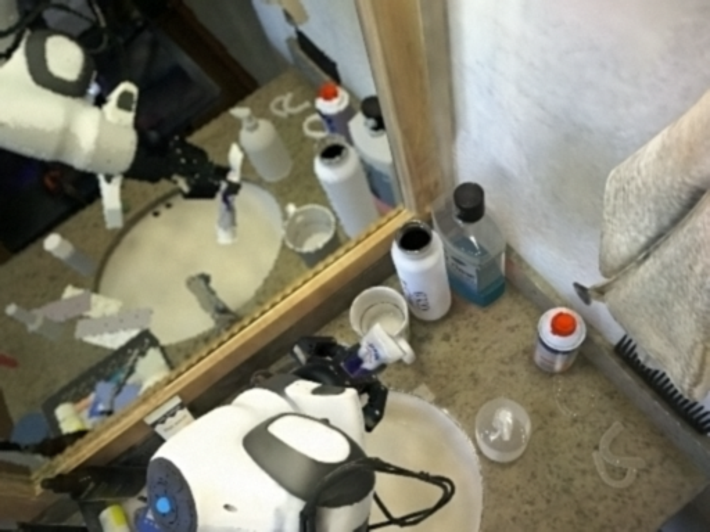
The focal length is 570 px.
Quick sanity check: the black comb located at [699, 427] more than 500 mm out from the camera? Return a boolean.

True

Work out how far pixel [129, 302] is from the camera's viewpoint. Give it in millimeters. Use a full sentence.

In this image, the depth of pixel [129, 302] is roughly 684 mm.

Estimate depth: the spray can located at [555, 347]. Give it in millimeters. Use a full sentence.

The spray can located at [555, 347] lies at roughly 793 mm from the camera.

